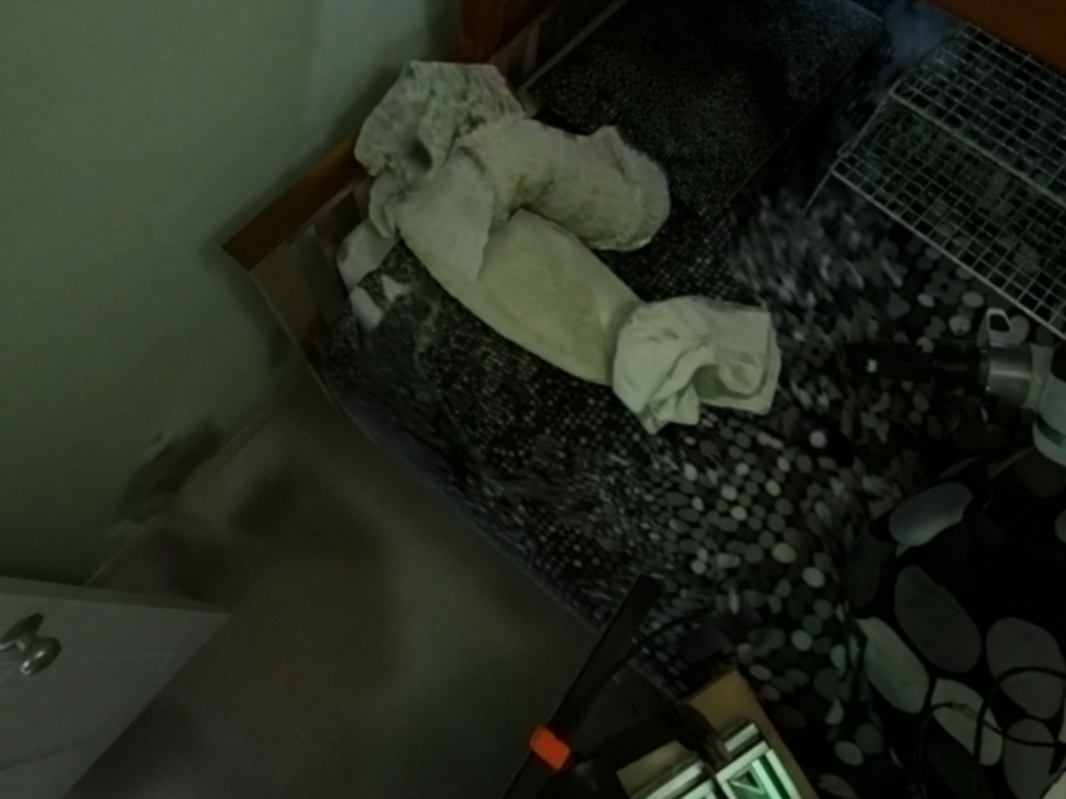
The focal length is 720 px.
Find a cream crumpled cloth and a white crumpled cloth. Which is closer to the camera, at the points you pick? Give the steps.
Cream crumpled cloth: at (528, 207), depth ~ 129.0 cm
White crumpled cloth: at (690, 347), depth ~ 114.4 cm
Compare the depths: 114.4 < 129.0
Closer to the camera: white crumpled cloth
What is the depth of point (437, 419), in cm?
126.2
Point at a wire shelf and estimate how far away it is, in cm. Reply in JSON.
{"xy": [935, 45], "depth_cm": 109.9}
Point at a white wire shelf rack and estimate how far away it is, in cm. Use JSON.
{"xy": [879, 120], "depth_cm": 128.0}
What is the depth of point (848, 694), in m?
1.053
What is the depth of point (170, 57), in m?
0.991
